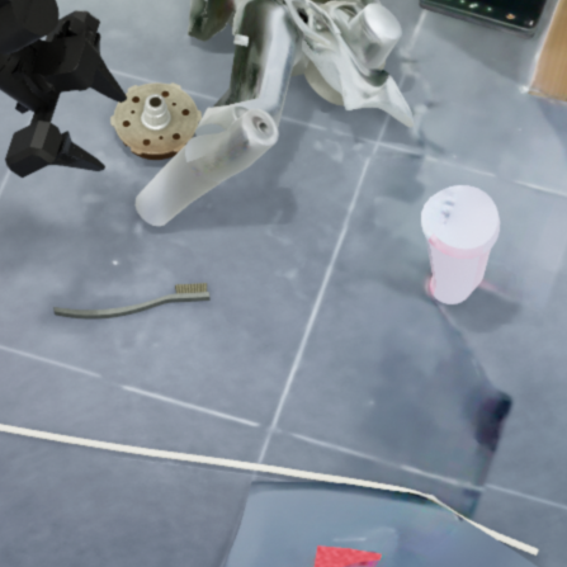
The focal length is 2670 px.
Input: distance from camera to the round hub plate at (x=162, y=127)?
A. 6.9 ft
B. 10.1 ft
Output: B.
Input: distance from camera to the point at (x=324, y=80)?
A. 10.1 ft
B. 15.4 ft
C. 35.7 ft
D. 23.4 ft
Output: A.
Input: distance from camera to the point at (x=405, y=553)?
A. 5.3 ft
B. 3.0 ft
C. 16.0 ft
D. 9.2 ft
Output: D.
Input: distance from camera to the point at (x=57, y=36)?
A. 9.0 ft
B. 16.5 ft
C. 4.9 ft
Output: A.
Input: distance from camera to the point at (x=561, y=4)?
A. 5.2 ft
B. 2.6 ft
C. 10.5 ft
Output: C.
